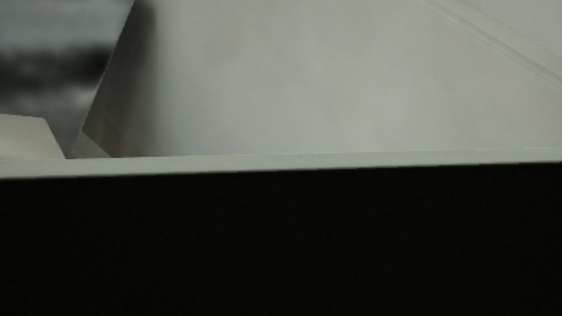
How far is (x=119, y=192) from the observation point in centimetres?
59.3

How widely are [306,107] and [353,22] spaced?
0.155 ft

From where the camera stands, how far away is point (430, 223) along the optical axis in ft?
2.14

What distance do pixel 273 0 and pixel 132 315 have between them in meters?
0.32

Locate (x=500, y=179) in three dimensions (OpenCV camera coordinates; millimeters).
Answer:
(65, 6, 661)

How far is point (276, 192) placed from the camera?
0.62 metres

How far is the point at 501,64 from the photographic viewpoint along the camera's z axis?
78.5cm

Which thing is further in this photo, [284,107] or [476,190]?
[284,107]

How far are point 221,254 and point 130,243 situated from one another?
3.0cm

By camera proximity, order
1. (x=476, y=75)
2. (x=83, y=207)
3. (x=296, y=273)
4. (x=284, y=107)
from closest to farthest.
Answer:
(x=83, y=207), (x=296, y=273), (x=476, y=75), (x=284, y=107)

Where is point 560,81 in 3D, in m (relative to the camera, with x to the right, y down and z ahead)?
(0.096, -0.026, 0.759)

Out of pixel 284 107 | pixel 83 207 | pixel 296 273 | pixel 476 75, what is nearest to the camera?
pixel 83 207

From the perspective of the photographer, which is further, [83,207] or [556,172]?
[556,172]

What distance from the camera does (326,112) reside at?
2.890ft

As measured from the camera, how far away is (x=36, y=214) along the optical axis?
0.58m

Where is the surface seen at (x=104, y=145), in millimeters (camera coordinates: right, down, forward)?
(-83, -6, 1041)

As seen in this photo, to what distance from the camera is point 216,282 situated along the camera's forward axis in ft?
2.04

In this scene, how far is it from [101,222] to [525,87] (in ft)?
0.75

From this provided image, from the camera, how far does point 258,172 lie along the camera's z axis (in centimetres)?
61.4

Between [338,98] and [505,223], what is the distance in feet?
0.70

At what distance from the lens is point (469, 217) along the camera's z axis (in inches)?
26.01

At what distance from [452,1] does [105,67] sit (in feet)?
0.75
